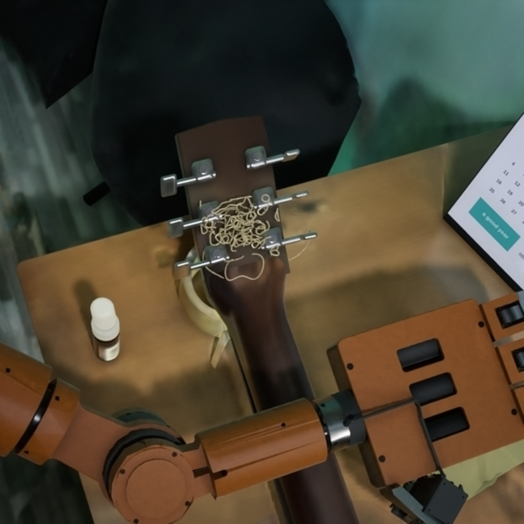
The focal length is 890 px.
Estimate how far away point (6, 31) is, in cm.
147.9
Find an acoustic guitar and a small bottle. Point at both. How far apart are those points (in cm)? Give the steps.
Acoustic guitar: at (231, 278), depth ~ 81.6 cm
Small bottle: at (106, 349), depth ~ 81.7 cm
Offset across the image ~ 13.3 cm
Depth offset = 81.7 - 81.6 = 0.1 cm
Total distance = sqrt(offset across the image**2 + depth offset**2) = sqrt(13.3**2 + 0.1**2) = 13.3 cm
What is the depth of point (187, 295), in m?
0.839
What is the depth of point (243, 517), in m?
0.803
